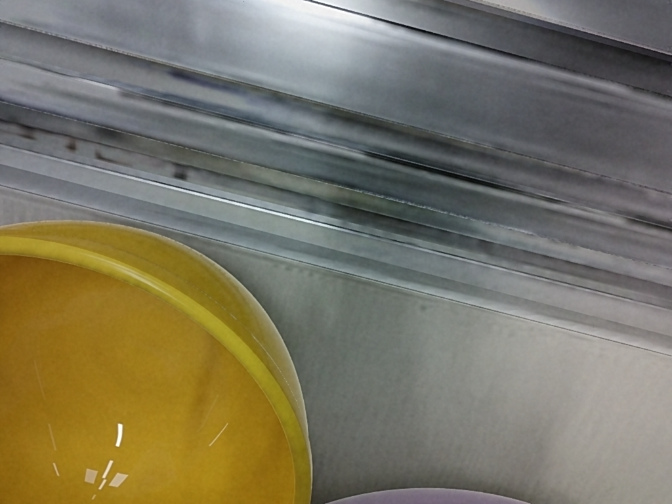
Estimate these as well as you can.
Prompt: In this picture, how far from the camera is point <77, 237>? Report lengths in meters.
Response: Maybe 0.089 m.

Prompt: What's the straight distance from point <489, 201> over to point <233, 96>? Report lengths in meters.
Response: Looks like 0.072 m.

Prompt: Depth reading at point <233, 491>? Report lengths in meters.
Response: Maybe 0.146 m.

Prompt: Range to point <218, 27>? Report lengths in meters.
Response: Roughly 0.111 m from the viewpoint.

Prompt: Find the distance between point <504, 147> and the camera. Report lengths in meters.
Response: That's 0.118 m.

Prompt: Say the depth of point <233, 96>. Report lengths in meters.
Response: That's 0.125 m.

